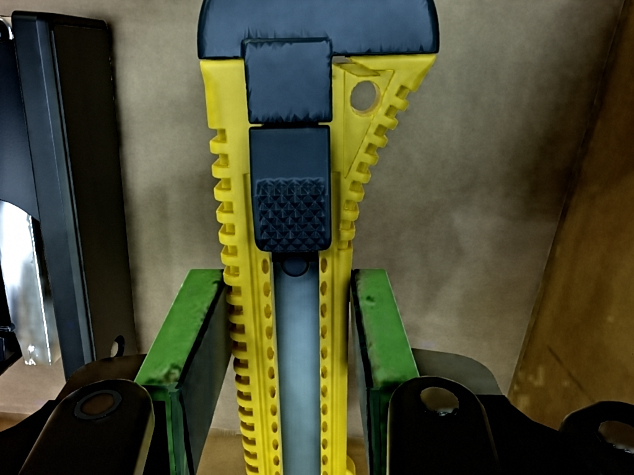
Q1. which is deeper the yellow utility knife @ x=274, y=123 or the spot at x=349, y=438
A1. spot at x=349, y=438

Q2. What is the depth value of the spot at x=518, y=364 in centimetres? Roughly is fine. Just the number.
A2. 18

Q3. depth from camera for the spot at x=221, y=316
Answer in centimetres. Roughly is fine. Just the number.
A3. 9

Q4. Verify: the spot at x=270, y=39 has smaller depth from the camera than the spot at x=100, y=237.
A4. Yes

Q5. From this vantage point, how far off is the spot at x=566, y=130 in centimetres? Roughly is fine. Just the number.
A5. 15

